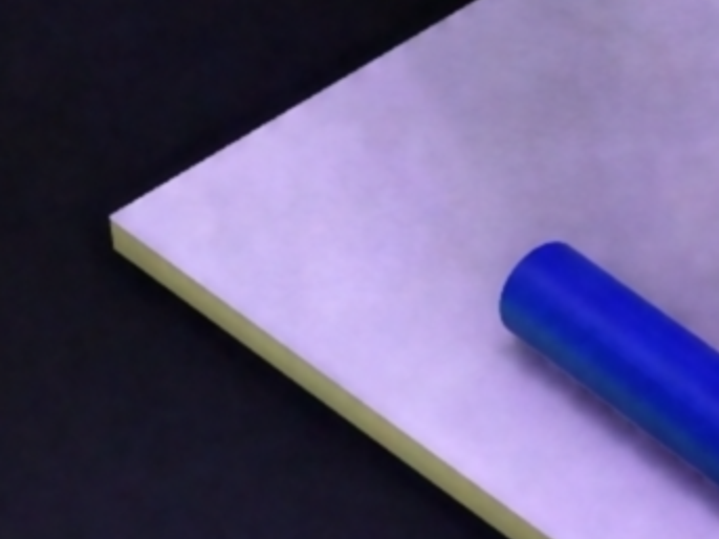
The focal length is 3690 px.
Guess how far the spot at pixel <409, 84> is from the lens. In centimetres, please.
roughly 56.5 centimeters
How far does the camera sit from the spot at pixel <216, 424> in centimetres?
roughly 51.9 centimeters
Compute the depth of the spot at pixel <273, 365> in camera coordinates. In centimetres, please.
roughly 52.7 centimeters
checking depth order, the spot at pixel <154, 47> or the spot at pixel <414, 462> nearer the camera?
the spot at pixel <414, 462>
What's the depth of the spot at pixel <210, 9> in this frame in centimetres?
roughly 59.3 centimeters
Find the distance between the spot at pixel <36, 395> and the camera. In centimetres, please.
roughly 52.6 centimeters
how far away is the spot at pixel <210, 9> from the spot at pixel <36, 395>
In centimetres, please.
roughly 9.3 centimeters
